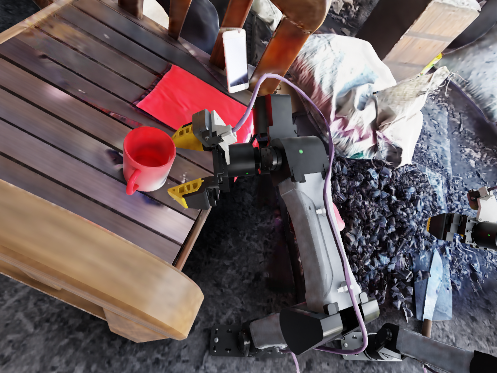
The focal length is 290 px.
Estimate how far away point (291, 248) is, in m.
0.887
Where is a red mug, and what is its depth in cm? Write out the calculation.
Position in the image: (150, 159)
Edge pixels: (149, 126), (149, 191)
Size in the image = 191 − 126 = 65 px
Actual size ≈ 11.3 cm
Distance = focal length × actual size ÷ size in the image = 290 × 11.3 ÷ 65 = 50.4 cm
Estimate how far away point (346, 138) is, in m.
1.073
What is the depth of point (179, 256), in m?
0.485
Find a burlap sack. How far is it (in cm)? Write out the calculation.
Position in the image: (412, 96)
Edge pixels: (407, 81), (418, 111)
Size in the image = √((418 − 407)² + (111 − 81)²) = 32 px
Actual size ≈ 10.9 cm
Distance = focal length × actual size ÷ size in the image = 290 × 10.9 ÷ 32 = 98.8 cm
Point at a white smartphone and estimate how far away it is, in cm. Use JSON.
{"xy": [240, 63], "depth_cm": 67.1}
